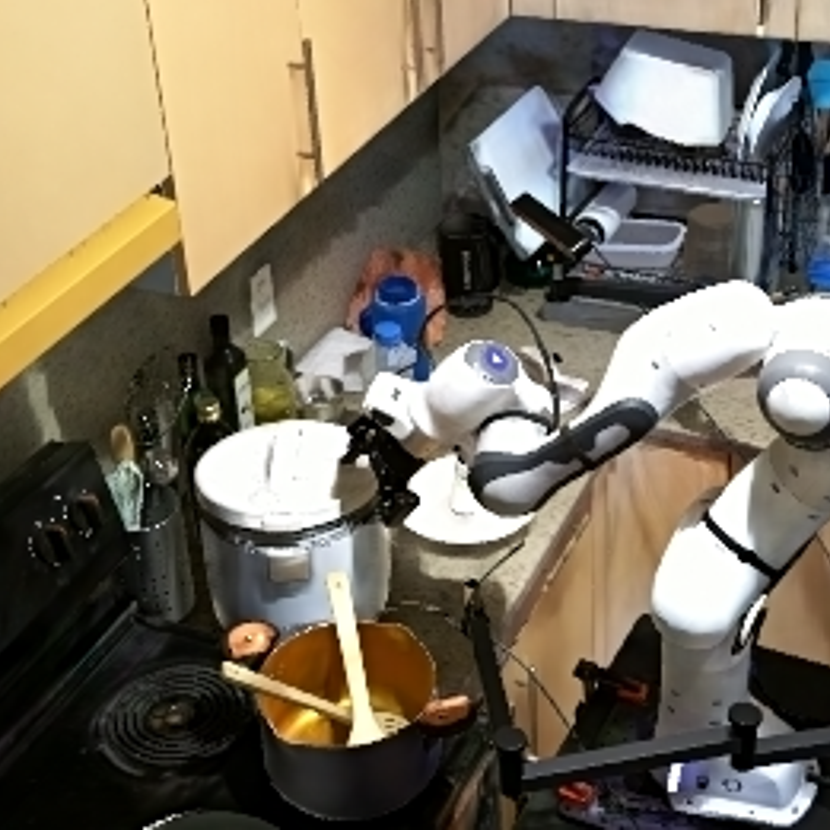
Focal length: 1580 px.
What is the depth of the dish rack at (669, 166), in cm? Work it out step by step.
Real size: about 47.8 cm
Edges: (559, 174), (817, 198)
Size in pixels = sqrt((817 - 559)^2 + (198 - 174)^2) = 259 px
Depth = focal length * real size / size in pixels = 1580 * 47.8 / 259 = 291.6 cm
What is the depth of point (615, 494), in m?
2.842
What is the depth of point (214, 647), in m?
2.226
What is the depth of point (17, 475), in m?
2.123
